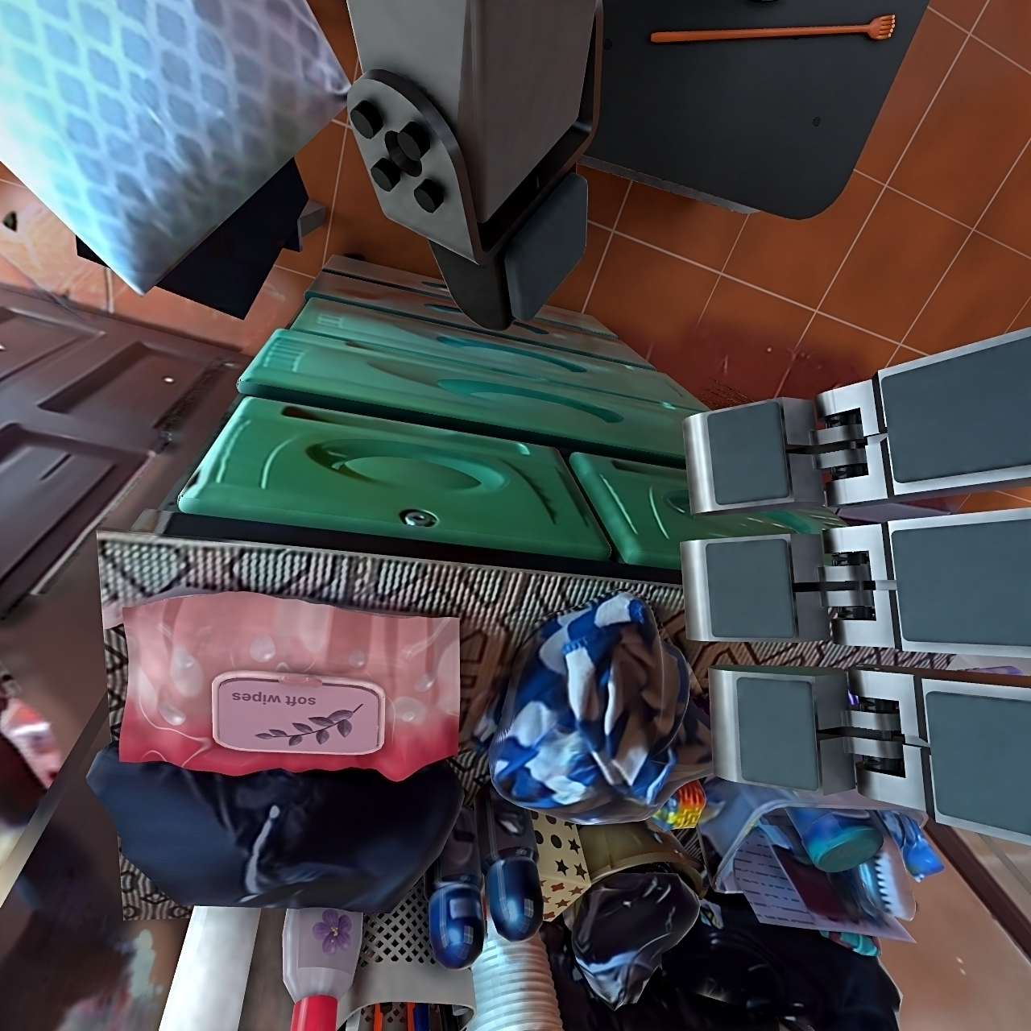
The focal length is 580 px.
What size is the pink wipes pack at (394, 676) along its longest edge? Roughly is fine. Say it as you would aloud.
nineteen centimetres
Check whether the width of the blue patterned cloth at (579, 737) is under 9 centimetres. Return a boolean.
false
What's the length of the vector from the blue patterned cloth at (579, 737) to the pink wipes pack at (394, 676)? Roughly is fine. Say it as you would aloud.
twelve centimetres
Say the depth of the pink wipes pack at (394, 676). Roughly is fine. Say it as you would aloud.
thirty-three centimetres
Please report the distance between the lens and the blue patterned cloth at (579, 737). Roughly is fine. Say it as you would aloud.
thirty-six centimetres
